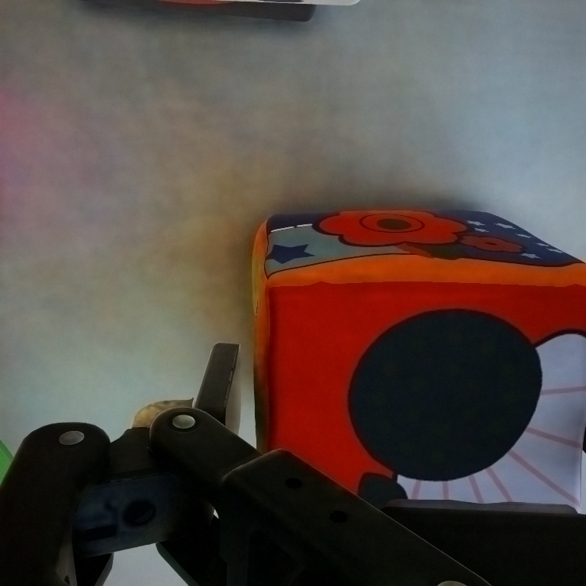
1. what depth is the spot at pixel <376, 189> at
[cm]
19.5
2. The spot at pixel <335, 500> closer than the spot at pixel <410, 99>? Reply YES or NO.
YES
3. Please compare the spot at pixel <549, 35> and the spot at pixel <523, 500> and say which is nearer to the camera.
spot at pixel <523, 500>
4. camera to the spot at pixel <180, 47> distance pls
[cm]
18.2
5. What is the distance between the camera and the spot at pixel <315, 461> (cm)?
13.2
